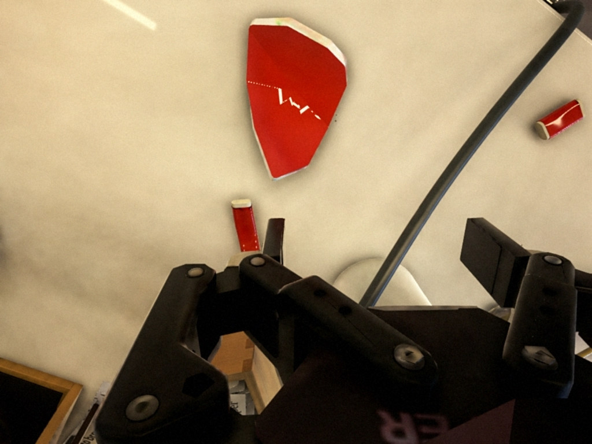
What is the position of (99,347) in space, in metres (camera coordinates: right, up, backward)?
(-0.185, -0.118, -0.342)

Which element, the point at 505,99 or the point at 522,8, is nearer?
the point at 505,99

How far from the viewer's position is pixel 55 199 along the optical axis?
0.935ft

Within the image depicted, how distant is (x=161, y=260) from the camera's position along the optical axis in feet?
1.013

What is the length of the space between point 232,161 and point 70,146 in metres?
0.119

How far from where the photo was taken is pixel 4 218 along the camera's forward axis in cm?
29.0

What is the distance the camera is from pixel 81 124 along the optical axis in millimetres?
264

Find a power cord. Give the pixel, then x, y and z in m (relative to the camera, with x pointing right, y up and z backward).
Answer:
[384, 278], at (0.050, -0.032, -0.206)

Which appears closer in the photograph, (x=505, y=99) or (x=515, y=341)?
(x=515, y=341)

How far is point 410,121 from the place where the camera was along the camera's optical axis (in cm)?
27.0

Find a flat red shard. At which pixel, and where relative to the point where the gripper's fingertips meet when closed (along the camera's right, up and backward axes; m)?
(310, 81), offset (-0.023, 0.101, -0.081)

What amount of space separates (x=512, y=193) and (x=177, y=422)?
30.8cm

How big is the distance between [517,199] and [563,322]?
25.1cm

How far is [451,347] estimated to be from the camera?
0.271ft

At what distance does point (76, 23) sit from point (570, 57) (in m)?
0.338

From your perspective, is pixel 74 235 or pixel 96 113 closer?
pixel 96 113

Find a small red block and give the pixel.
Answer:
[577, 112]

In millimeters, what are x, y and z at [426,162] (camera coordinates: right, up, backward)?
(101, 46, -282)

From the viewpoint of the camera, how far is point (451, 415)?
66mm

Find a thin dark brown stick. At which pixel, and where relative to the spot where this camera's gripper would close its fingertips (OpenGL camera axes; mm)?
[82,433], offset (-227, -188, -159)

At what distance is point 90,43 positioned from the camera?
244 millimetres
